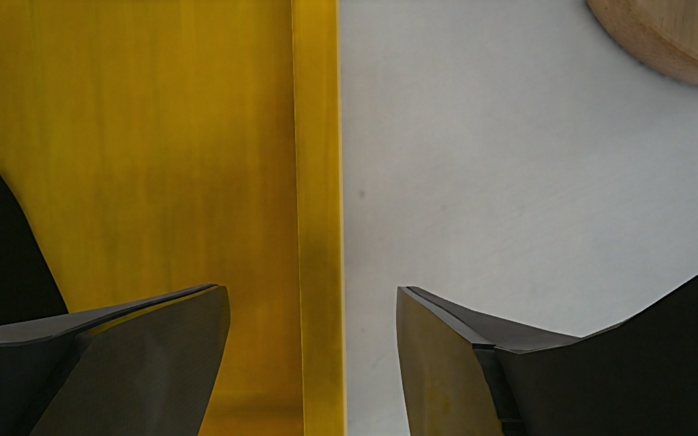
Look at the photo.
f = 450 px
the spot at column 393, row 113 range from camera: 7.6 in
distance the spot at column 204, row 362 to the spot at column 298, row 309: 3.7 in
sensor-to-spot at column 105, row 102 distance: 7.4 in
